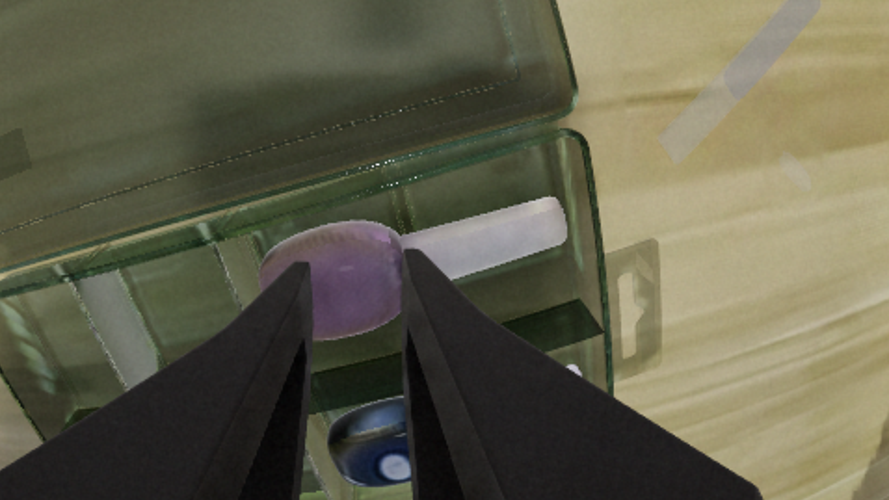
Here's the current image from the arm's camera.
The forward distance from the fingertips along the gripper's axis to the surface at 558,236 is 42 millimeters.
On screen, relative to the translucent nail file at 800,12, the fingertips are lower.
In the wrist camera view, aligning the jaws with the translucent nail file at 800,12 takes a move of 150 millimeters to the right and 48 millimeters up.
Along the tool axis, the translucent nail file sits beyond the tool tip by 73 millimeters.
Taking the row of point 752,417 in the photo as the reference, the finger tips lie above it.
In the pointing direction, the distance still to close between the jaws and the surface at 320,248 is 40 millimeters.
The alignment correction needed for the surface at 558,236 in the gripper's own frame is 56 millimeters to the right and 20 millimeters down.
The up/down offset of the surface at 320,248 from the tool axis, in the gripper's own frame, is 22 millimeters down.
